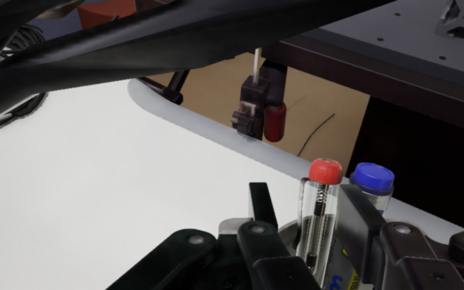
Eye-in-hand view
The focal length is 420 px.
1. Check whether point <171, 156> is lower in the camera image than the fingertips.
No.
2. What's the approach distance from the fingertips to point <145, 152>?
Point <145, 152>: 0.196 m.
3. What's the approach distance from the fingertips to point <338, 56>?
Point <338, 56>: 0.202 m.
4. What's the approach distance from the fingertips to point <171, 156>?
Point <171, 156>: 0.192 m.
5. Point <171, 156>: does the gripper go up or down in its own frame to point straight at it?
Go down.
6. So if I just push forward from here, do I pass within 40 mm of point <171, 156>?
No
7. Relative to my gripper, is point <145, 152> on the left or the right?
Left, that's it.
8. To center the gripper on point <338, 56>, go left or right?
Right for point <338, 56>.
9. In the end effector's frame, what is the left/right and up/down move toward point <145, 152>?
Shift 0.105 m left and 0.041 m down.
